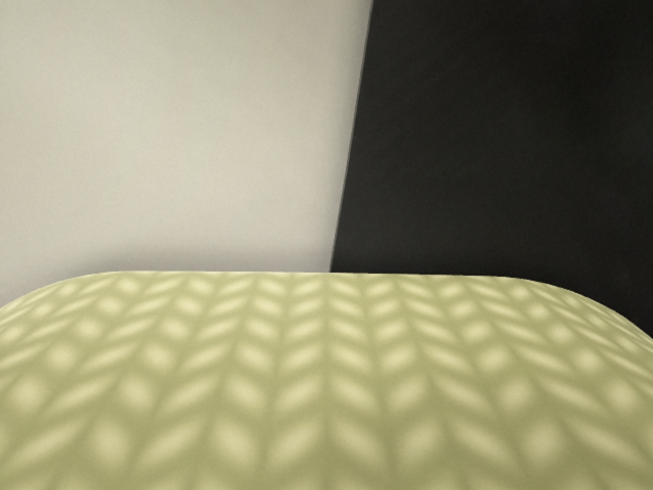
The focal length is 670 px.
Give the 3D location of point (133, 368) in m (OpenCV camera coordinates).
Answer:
(-0.018, 0.011, 0.062)

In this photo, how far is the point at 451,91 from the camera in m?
0.095

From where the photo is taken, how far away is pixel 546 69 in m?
0.094

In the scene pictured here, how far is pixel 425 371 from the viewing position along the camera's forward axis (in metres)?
0.062

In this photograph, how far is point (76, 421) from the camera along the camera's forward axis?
0.174ft

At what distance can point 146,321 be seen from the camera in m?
0.074

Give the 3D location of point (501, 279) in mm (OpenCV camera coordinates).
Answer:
(24, 5, 93)

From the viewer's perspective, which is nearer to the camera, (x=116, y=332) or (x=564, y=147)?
(x=116, y=332)

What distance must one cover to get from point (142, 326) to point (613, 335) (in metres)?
0.053

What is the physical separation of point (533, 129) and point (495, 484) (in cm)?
6.4

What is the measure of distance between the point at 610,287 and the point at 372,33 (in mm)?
55

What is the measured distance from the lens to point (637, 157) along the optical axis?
9.8 cm

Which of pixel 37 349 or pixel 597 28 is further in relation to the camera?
pixel 597 28

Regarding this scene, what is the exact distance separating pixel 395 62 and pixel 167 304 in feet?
0.149

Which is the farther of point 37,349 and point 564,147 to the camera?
point 564,147

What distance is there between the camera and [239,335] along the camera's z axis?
7.0 cm

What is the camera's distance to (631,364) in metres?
0.065

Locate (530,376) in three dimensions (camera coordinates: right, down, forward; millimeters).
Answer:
(19, 12, 61)

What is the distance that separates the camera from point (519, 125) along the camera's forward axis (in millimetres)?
96

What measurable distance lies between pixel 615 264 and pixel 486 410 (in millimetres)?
60

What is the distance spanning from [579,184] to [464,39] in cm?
2.8
